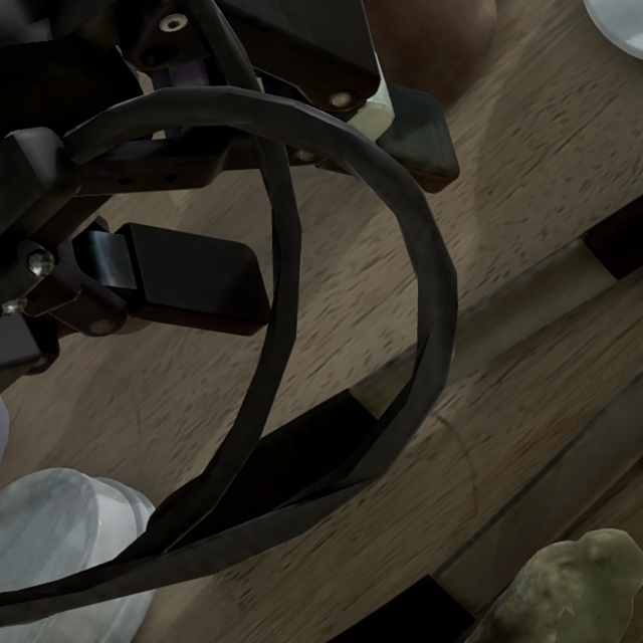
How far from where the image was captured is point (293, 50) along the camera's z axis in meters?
0.427

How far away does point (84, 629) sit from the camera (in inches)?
25.35

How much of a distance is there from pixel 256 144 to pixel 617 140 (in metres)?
0.314

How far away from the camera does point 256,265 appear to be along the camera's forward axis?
538 mm

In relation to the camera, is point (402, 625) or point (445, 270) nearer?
point (445, 270)

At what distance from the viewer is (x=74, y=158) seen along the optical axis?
0.307m

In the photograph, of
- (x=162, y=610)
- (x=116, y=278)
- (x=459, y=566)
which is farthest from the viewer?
(x=162, y=610)

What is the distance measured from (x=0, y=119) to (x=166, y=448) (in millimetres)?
280

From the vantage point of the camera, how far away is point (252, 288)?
533 millimetres

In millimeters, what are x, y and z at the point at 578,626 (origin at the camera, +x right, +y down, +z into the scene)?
(52, 62, 469)

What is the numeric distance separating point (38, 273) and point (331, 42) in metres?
0.137

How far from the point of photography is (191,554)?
1.106 feet

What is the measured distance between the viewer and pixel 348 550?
0.612 metres

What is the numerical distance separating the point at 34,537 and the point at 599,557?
0.247 m

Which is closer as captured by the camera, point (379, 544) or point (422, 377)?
point (422, 377)

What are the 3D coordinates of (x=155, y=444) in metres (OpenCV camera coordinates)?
(-0.051, 0.038, 0.702)

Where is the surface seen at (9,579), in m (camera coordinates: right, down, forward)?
(-0.091, 0.075, 0.670)

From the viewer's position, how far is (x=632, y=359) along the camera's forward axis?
58.6cm

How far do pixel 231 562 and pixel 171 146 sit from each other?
12.9cm

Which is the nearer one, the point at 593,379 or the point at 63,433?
the point at 593,379

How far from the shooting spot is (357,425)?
0.621 metres

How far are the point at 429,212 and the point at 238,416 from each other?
0.057 meters

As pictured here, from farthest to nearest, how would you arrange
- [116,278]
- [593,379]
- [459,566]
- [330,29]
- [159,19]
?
[593,379] > [459,566] > [116,278] > [330,29] > [159,19]
